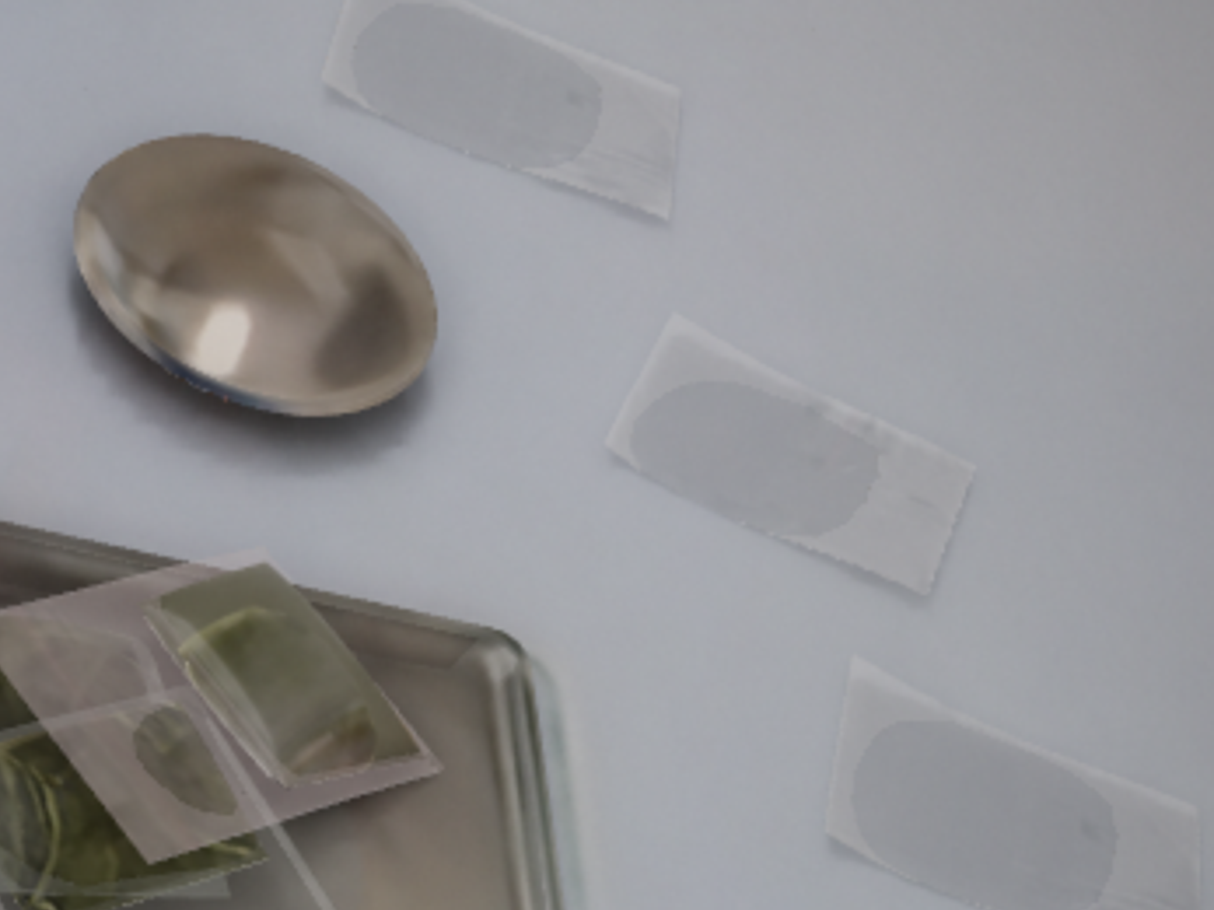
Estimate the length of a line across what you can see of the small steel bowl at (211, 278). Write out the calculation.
Physical size ≈ 9.0 cm
Edge pixels: (84, 189), (426, 360)
Size in pixels = √((426 − 84)² + (360 − 189)²) = 382 px
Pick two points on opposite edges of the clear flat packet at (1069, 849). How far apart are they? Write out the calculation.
Physical size ≈ 9.3 cm
Edge pixels: (836, 746), (1199, 907)
Size in pixels = √((1199 − 836)² + (907 − 746)²) = 397 px
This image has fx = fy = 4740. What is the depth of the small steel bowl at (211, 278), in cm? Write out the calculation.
Depth = focal length × physical size / size in pixels = 4740 × 9.0 / 382 = 111.7 cm
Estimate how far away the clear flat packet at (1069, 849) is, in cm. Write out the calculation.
Depth = focal length × physical size / size in pixels = 4740 × 9.3 / 397 = 111.0 cm
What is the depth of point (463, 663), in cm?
107.2
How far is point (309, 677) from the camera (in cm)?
102.6
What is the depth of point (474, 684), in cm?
107.2
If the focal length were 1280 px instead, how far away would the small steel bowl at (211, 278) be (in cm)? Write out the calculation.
Depth = focal length × physical size / size in pixels = 1280 × 9.0 / 382 = 30.2 cm
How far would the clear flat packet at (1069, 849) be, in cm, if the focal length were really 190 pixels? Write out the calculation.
Depth = focal length × physical size / size in pixels = 190 × 9.3 / 397 = 4.5 cm
